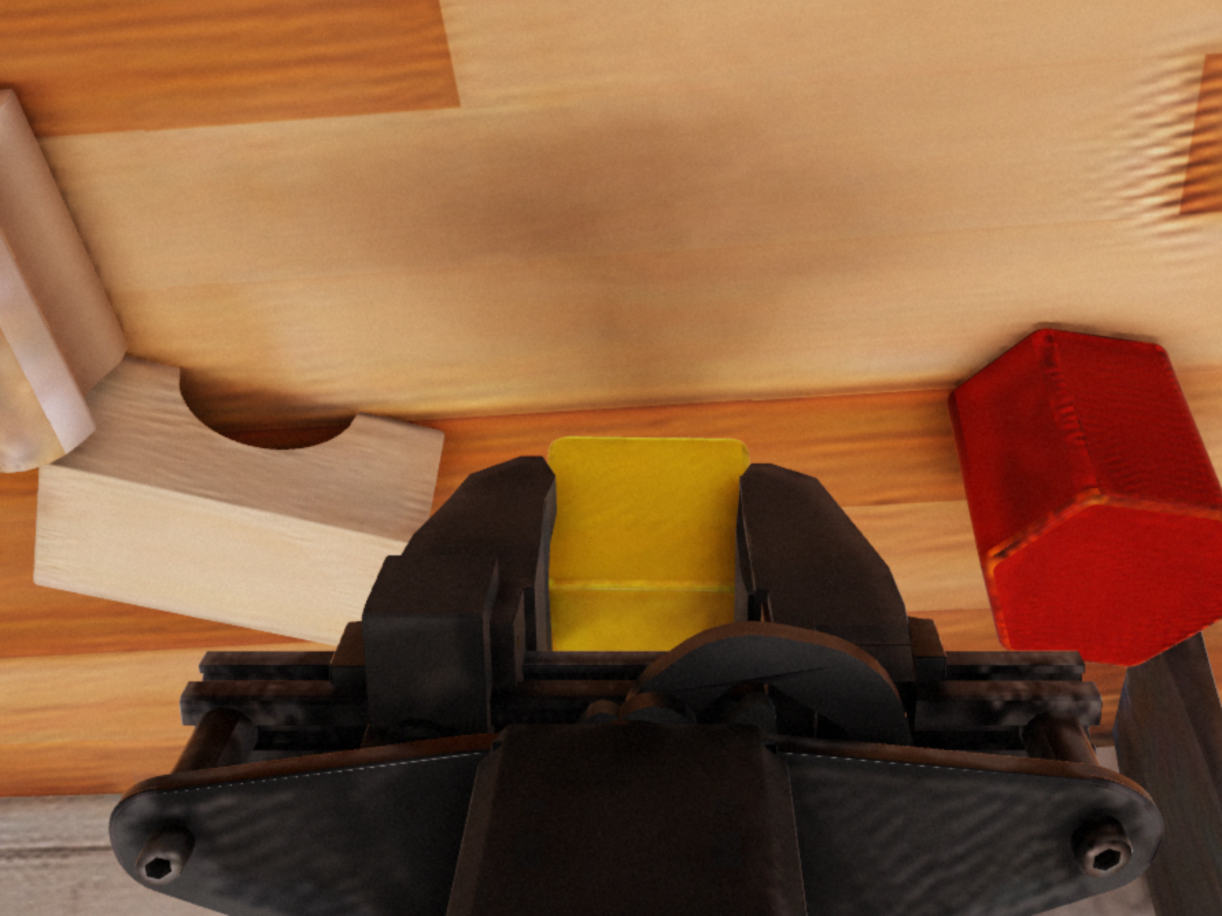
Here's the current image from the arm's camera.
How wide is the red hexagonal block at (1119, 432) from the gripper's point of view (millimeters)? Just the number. 37
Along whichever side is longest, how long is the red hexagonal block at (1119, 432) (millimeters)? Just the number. 56
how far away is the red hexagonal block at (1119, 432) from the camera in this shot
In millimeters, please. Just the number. 222
